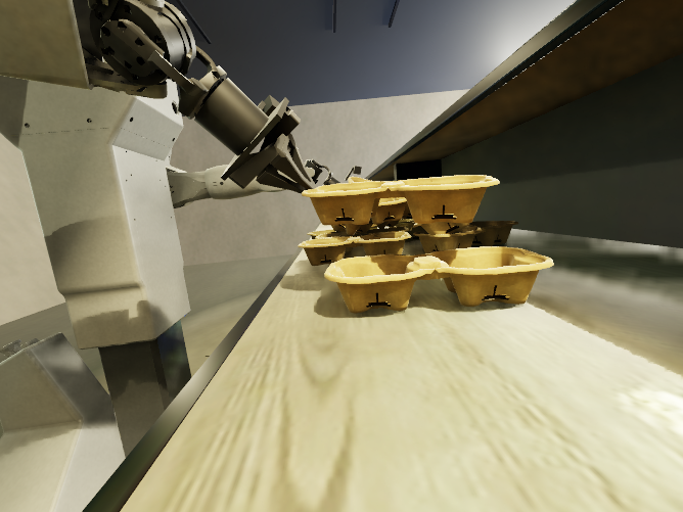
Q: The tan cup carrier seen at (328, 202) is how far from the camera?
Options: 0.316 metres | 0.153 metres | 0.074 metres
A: 0.316 metres
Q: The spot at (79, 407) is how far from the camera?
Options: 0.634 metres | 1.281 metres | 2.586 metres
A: 0.634 metres
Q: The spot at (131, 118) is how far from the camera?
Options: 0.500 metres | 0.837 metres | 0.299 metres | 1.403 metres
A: 0.500 metres
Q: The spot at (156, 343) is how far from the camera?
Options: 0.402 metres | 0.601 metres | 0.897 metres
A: 0.601 metres
